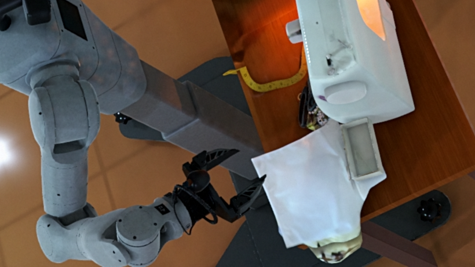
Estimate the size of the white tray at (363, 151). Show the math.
Actual size: about 12.0 cm
Opposite edges: (355, 120), (368, 178)
Size in pixels = sqrt((368 - 355)^2 + (178 - 120)^2) = 59 px
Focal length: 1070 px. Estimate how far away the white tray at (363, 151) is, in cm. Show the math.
Depth = focal length * actual size / size in pixels = 1070 * 12.0 / 59 = 217.6 cm
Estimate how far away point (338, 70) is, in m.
1.967
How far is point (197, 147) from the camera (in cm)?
273.7
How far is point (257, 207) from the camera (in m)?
3.078
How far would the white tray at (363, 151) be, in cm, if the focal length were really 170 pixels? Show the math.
Depth = focal length * actual size / size in pixels = 170 * 12.0 / 59 = 34.6 cm
